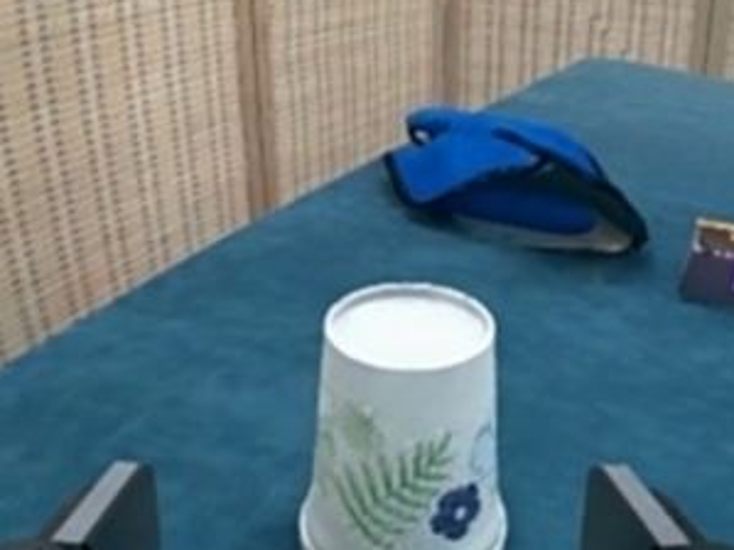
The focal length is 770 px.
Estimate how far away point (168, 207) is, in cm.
88.0
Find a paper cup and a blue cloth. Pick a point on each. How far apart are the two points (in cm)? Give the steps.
Paper cup: pixel (403, 406), depth ≈ 20.7 cm
Blue cloth: pixel (514, 192), depth ≈ 48.4 cm
Offset in the image plane ≈ 13.5 cm
Depth offset = 48.4 − 20.7 = 27.7 cm
Straight-line distance = √(offset in the image plane² + depth offset²) = √(13.5² + 27.7²) = 30.8 cm
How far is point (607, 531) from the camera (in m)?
0.13
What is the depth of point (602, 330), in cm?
39.4
